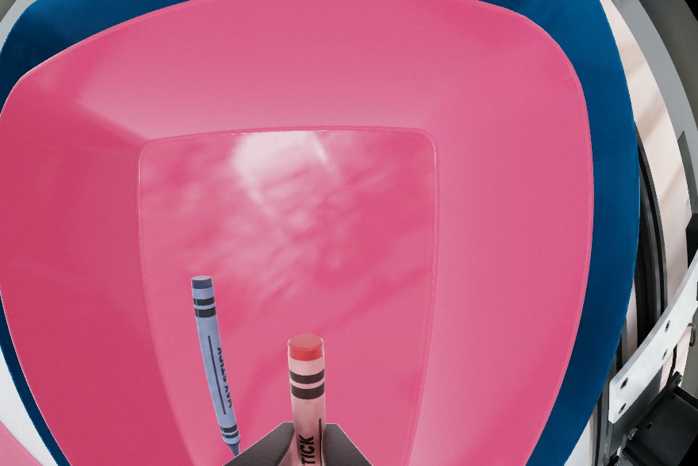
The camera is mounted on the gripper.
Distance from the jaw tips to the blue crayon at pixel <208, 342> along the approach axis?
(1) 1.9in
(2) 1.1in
2
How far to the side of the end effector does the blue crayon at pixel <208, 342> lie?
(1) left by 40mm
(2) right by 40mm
1
